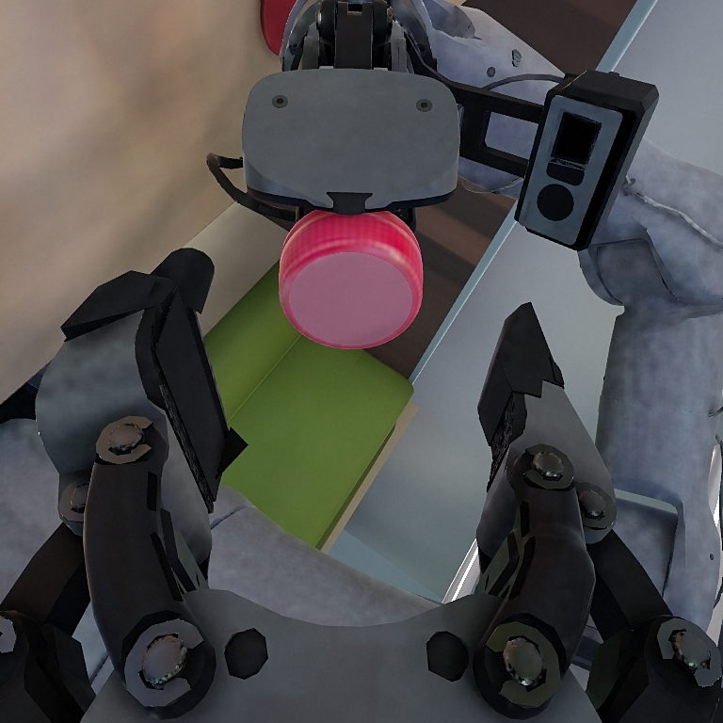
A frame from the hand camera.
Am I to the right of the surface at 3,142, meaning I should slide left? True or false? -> True
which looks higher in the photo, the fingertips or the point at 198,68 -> The point at 198,68
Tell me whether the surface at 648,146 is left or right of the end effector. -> Right
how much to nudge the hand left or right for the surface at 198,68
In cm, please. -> 11.2 centimeters left
